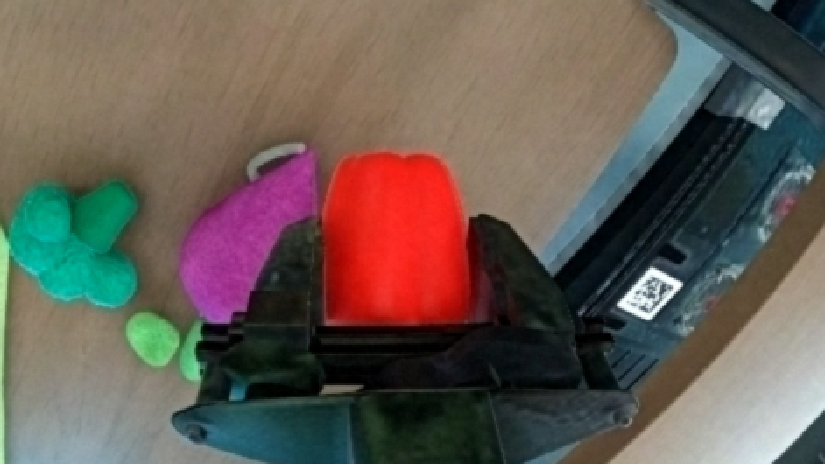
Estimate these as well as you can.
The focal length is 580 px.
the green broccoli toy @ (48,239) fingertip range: 0.12 metres
